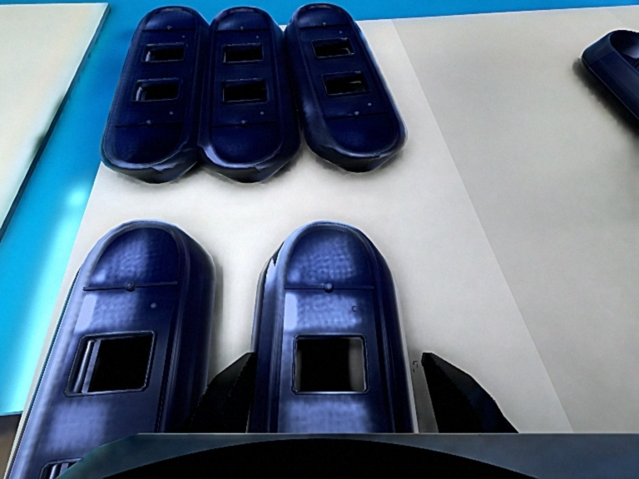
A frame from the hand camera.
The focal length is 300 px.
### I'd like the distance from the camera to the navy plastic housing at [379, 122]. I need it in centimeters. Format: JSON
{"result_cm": 17}

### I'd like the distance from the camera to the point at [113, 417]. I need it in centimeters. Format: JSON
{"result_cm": 10}

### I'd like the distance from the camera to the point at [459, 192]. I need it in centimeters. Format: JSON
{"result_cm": 17}

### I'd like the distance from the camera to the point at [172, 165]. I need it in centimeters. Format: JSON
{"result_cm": 15}

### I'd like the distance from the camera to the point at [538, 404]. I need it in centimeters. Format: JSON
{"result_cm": 12}

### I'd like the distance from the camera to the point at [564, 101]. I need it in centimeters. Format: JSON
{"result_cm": 20}

